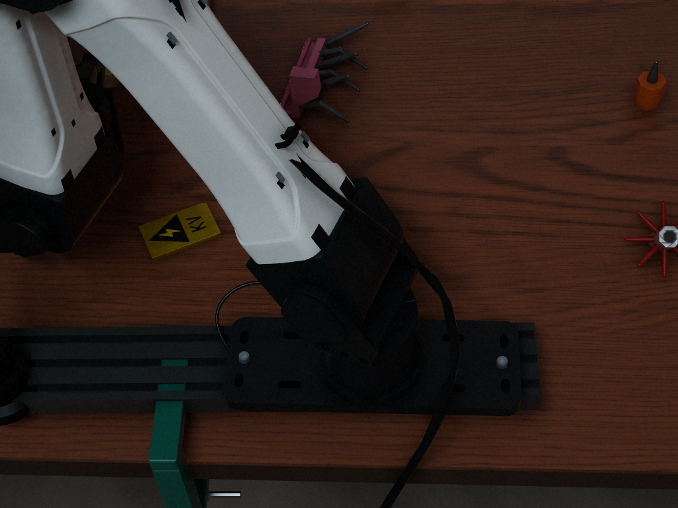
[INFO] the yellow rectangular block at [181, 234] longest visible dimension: 58mm
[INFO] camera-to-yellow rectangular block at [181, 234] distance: 902mm
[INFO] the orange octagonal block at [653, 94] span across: 23mm
